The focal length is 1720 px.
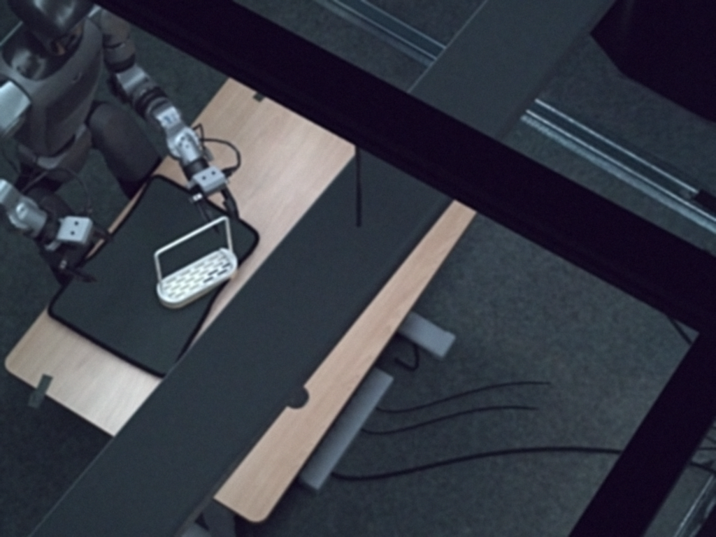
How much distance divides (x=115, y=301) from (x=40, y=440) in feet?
2.289

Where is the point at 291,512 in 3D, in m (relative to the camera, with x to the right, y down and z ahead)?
(-0.146, 0.542, 3.804)

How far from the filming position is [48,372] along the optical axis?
326.2 cm

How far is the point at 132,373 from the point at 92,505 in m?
1.662

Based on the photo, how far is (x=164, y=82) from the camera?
4314 millimetres

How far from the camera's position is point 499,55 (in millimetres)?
1837

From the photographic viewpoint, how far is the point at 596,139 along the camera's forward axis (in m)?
4.167

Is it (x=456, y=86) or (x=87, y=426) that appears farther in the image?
(x=87, y=426)

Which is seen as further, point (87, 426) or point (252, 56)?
point (87, 426)

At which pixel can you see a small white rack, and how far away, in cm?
(188, 277), 333.2 cm

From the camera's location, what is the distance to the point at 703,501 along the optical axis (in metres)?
3.752

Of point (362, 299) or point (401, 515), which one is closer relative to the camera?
point (362, 299)

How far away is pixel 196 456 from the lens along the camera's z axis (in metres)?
1.631

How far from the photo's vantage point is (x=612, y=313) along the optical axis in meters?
4.012

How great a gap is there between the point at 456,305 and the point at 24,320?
1.014 m

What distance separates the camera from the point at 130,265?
336.0 centimetres

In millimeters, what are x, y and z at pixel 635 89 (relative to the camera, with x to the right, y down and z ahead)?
(695, -448, 4288)

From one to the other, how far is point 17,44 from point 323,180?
0.715 m
